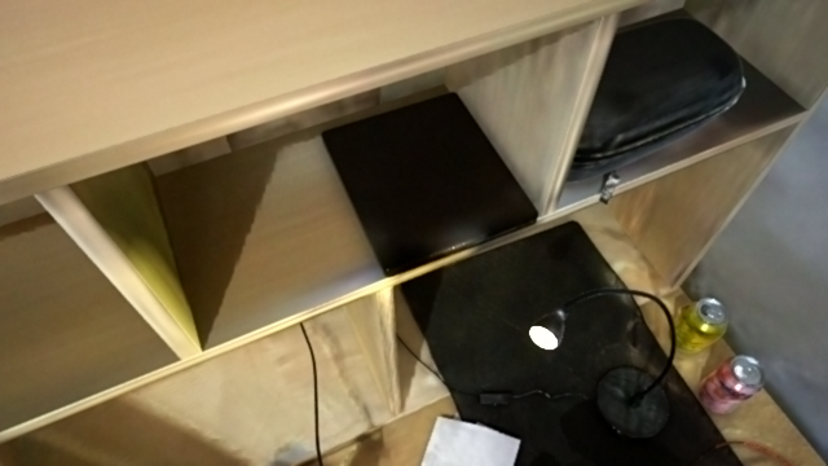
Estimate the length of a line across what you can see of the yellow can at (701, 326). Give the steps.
True size ≈ 8.4 cm
Edge pixels: (692, 302), (708, 345)
Size in pixels = √((708 − 692)² + (345 − 302)²) = 46 px
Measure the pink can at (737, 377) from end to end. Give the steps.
True size ≈ 12.3 cm
Edge pixels: (702, 403), (759, 363)
Size in pixels = √((759 − 702)² + (403 − 363)²) = 70 px
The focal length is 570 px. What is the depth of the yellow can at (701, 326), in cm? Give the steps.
Distance from the camera = focal length × true size ÷ size in pixels = 570 × 8.4 ÷ 46 = 104.1 cm
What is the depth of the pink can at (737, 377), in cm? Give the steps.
Distance from the camera = focal length × true size ÷ size in pixels = 570 × 12.3 ÷ 70 = 100.2 cm
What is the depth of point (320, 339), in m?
1.05
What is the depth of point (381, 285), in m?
0.59
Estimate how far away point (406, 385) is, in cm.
100.4
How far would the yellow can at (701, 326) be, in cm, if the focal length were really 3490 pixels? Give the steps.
Distance from the camera = focal length × true size ÷ size in pixels = 3490 × 8.4 ÷ 46 = 637.3 cm
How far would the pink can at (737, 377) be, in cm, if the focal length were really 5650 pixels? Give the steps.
Distance from the camera = focal length × true size ÷ size in pixels = 5650 × 12.3 ÷ 70 = 992.8 cm
